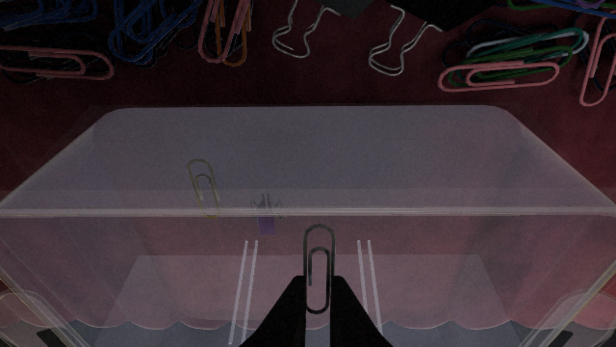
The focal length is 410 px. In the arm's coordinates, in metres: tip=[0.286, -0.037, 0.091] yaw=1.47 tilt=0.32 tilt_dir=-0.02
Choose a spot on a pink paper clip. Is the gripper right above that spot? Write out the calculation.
Pink paper clip: pixel (589, 68)
Spot straight below the gripper: (317, 187)
Error right in the picture ~ 0.072 m
Error up in the picture ~ 0.045 m
Picture right, in the arm's axes = (cos(yaw), sin(yaw)) = (cos(1.47), sin(1.47)) = (0.101, 0.995)
Picture up, in the arm's axes = (-sin(yaw), cos(yaw)) = (-0.995, 0.101)
Move = error right * picture right + error up * picture up = 0.072 * (0.101, 0.995) + 0.045 * (-0.995, 0.101) = (-0.038, 0.076) m
Goal = tip + move = (0.286, -0.037) + (-0.038, 0.076) = (0.248, 0.039) m
Length of the move = sqrt((-0.038)**2 + 0.076**2) = 0.085 m
Lined up (within 0.02 m)? 0.085 >= 0.02, so no
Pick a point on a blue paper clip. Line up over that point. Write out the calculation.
Blue paper clip: pixel (149, 5)
Spot straight below the gripper: (317, 187)
Error right in the picture ~ -0.038 m
Error up in the picture ~ 0.067 m
Picture right, in the arm's axes = (cos(yaw), sin(yaw)) = (cos(1.47), sin(1.47)) = (0.101, 0.995)
Picture up, in the arm's axes = (-sin(yaw), cos(yaw)) = (-0.995, 0.101)
Move = error right * picture right + error up * picture up = -0.038 * (0.101, 0.995) + 0.067 * (-0.995, 0.101) = (-0.071, -0.031) m
Goal = tip + move = (0.286, -0.037) + (-0.071, -0.031) = (0.215, -0.068) m
Length of the move = sqrt((-0.071)**2 + (-0.031)**2) = 0.077 m
Lined up already (within 0.02 m)? 0.077 >= 0.02, so no
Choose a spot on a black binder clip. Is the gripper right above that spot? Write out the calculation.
Black binder clip: pixel (456, 14)
Spot straight below the gripper: (317, 187)
Error right in the picture ~ 0.032 m
Error up in the picture ~ 0.062 m
Picture right, in the arm's axes = (cos(yaw), sin(yaw)) = (cos(1.47), sin(1.47)) = (0.101, 0.995)
Picture up, in the arm's axes = (-sin(yaw), cos(yaw)) = (-0.995, 0.101)
Move = error right * picture right + error up * picture up = 0.032 * (0.101, 0.995) + 0.062 * (-0.995, 0.101) = (-0.058, 0.038) m
Goal = tip + move = (0.286, -0.037) + (-0.058, 0.038) = (0.228, 0.001) m
Length of the move = sqrt((-0.058)**2 + 0.038**2) = 0.069 m
Lined up (within 0.02 m)? 0.069 >= 0.02, so no
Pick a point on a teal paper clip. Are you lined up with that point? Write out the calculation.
Teal paper clip: pixel (533, 38)
Spot straight below the gripper: (317, 187)
Error right in the picture ~ 0.051 m
Error up in the picture ~ 0.056 m
Picture right, in the arm's axes = (cos(yaw), sin(yaw)) = (cos(1.47), sin(1.47)) = (0.101, 0.995)
Picture up, in the arm's axes = (-sin(yaw), cos(yaw)) = (-0.995, 0.101)
Move = error right * picture right + error up * picture up = 0.051 * (0.101, 0.995) + 0.056 * (-0.995, 0.101) = (-0.051, 0.056) m
Goal = tip + move = (0.286, -0.037) + (-0.051, 0.056) = (0.235, 0.019) m
Length of the move = sqrt((-0.051)**2 + 0.056**2) = 0.076 m
Lined up (within 0.02 m)? 0.076 >= 0.02, so no
